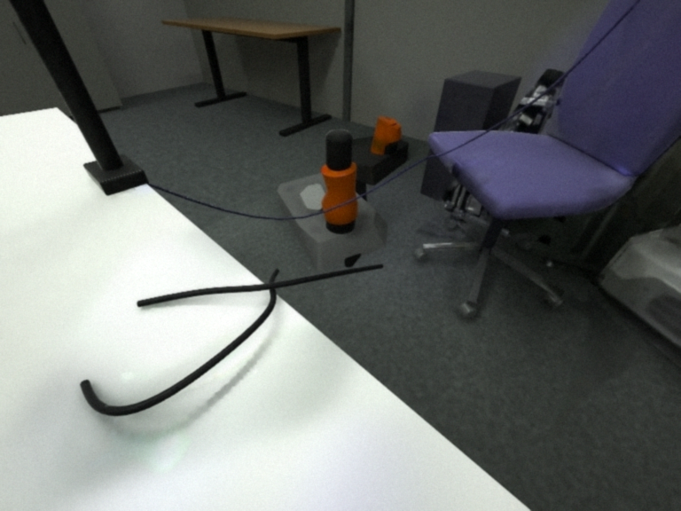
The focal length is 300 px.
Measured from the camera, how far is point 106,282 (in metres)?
0.306

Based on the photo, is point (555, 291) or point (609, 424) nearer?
point (609, 424)

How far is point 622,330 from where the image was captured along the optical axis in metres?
1.152

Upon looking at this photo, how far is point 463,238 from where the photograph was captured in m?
1.567

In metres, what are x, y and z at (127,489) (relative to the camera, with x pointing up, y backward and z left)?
(-0.142, -0.180, 0.130)

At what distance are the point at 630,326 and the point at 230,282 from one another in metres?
1.541

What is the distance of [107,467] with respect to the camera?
18.8 cm

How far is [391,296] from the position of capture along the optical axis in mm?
1260

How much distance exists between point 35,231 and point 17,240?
20mm

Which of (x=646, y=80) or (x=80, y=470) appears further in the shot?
(x=646, y=80)

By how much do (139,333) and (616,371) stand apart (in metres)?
1.410

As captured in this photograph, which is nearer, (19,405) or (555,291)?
(19,405)

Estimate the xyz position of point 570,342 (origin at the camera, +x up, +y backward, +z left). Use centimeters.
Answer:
(-32.7, -110.7, -86.2)

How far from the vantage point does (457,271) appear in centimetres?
138.2

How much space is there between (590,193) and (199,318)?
1.050 m

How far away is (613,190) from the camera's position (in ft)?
2.852

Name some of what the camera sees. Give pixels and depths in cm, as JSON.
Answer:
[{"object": "purple chair", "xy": [641, 59], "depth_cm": 87.6}]

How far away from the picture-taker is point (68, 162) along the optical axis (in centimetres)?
51.3
